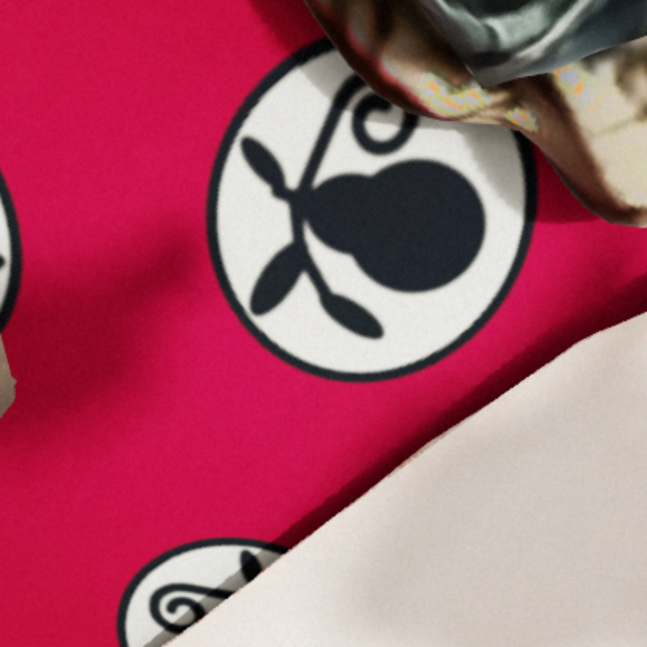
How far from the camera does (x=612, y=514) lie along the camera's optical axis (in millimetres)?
271

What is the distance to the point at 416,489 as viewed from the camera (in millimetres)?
274

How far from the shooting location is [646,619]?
285mm

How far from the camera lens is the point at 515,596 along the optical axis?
0.282 m

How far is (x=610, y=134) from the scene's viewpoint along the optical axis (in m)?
0.206

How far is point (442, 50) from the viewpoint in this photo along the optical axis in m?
0.215

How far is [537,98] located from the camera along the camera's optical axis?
8.44 inches

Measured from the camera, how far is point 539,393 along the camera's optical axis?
0.259m

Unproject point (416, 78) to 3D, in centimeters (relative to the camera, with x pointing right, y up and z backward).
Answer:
(2.7, 6.6, -22.0)

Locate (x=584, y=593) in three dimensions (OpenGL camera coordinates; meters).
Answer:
(0.109, -0.113, -0.281)

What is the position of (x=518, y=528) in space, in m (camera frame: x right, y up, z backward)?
(0.078, -0.083, -0.274)

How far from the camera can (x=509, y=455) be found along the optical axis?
266mm
